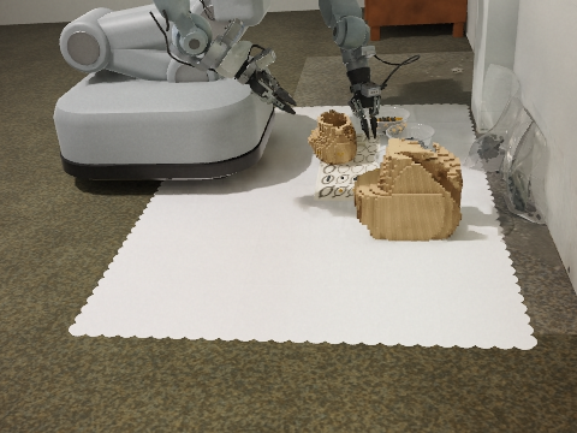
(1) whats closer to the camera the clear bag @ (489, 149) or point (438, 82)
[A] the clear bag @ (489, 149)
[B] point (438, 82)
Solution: [A]
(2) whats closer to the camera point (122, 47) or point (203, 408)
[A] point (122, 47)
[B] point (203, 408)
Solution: [B]
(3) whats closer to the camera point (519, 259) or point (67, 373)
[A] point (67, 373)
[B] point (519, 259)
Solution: [A]
